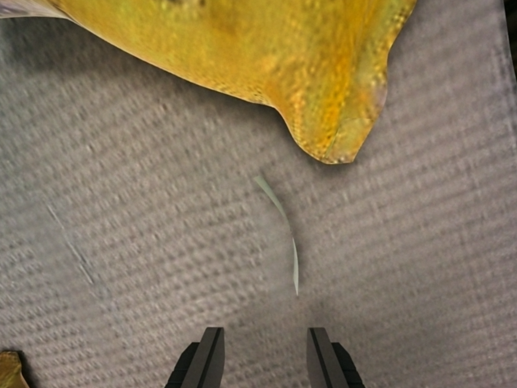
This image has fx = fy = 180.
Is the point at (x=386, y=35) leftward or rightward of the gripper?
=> The point at (x=386, y=35)? right.
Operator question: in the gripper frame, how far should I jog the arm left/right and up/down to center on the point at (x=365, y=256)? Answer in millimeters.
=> Shift 67 mm right and 21 mm up.
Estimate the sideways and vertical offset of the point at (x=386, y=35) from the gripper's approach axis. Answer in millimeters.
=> Shift 45 mm right and 126 mm up.
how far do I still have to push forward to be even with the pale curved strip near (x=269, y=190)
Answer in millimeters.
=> Estimated 42 mm.
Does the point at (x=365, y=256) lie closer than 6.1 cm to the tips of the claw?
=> no
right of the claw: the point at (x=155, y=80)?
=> no
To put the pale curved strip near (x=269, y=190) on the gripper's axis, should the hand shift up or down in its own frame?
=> It's up in the gripper's frame.
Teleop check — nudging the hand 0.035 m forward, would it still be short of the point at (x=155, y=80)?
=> yes
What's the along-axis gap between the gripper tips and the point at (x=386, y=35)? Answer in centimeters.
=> The point at (x=386, y=35): 1.0 cm.
